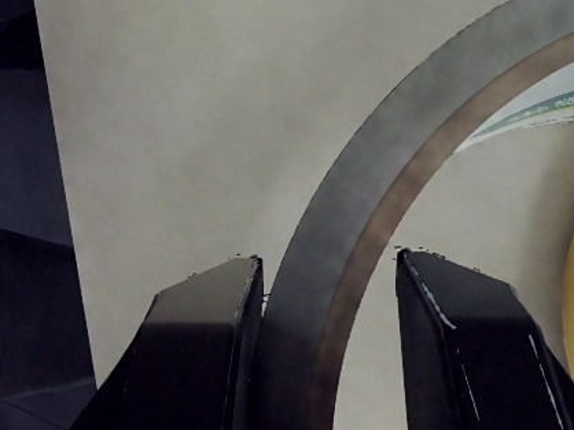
Please verify whether the lens is less than 5 cm from the clear tape roll at (567, 44).
Nope

Tell me the distance from the viewpoint to the spot at pixel (107, 118). Use a full sentence.
In this image, the depth of the spot at pixel (107, 118) is roughly 21 cm.

Estimate the camera's range to the spot at pixel (269, 275). Use a full sentence.
As far as I can tell, the spot at pixel (269, 275) is 21 cm from the camera.

what is distance of the spot at pixel (107, 28) to the camera
Use a full sentence.
Relative to the camera, the spot at pixel (107, 28) sits at a depth of 22 cm.

What's the depth to the spot at pixel (460, 275)? Use a full sentence.
In camera coordinates, the spot at pixel (460, 275) has a depth of 9 cm.

Is the spot at pixel (173, 291) more in the foreground than the spot at pixel (243, 125)?
Yep

Tell me the distance between the spot at pixel (460, 275) and the clear tape roll at (567, 44). Use a full sentence.
The distance from the spot at pixel (460, 275) to the clear tape roll at (567, 44) is 2 cm.

